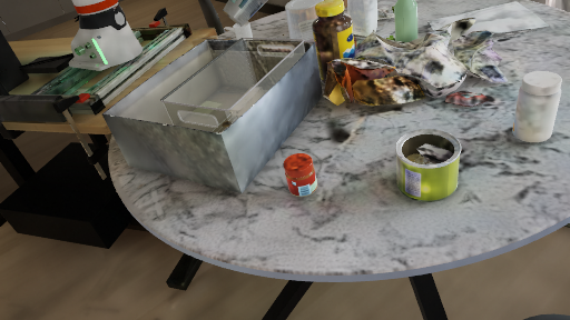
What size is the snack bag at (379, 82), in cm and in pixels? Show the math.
Real size ≈ 16.7 cm
Endpoints: (326, 81), (416, 83)
Apparent size = sqrt((416 - 326)^2 + (83 - 81)^2) = 90 px
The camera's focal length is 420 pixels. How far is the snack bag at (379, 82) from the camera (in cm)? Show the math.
Distance from the camera = focal length * real size / apparent size = 420 * 16.7 / 90 = 77.9 cm
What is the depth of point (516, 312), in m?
1.192
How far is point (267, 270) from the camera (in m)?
0.543
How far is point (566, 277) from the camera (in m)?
1.246
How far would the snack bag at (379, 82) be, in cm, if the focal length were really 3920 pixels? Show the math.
Distance from the camera = focal length * real size / apparent size = 3920 * 16.7 / 90 = 727.4 cm
